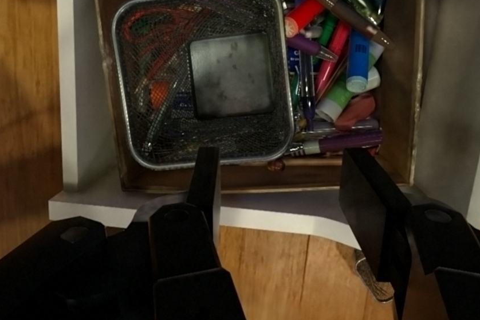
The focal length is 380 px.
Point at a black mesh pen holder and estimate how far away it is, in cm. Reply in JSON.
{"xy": [232, 64], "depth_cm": 31.4}
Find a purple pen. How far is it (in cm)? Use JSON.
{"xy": [319, 53], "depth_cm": 30.4}
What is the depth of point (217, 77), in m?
0.317
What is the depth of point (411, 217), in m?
0.078
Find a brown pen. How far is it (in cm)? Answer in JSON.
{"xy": [329, 0], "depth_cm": 29.2}
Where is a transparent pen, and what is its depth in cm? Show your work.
Position in the image: (306, 63)
Edge pixels: (302, 51), (307, 130)
Span in the image = sqrt((307 - 302)^2 + (130 - 51)^2) = 79 px
Physical span ≈ 6.6 cm
Depth = focal length * physical span / span in the image = 380 * 6.6 / 79 = 31.7 cm
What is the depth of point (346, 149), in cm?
11.8
